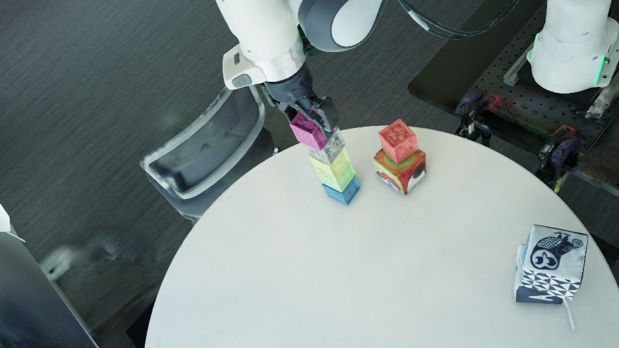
Measure how far the red block seen at <400, 149> and the green block seen at <344, 183> are from each other. (in centimeters)

14.2

camera to the red block seen at <400, 149> distance pls
(in centimeters)

96.8

Let me know whether the yellow-green block seen at <342, 158> is farther from the camera than 50cm. Answer yes or no.

yes

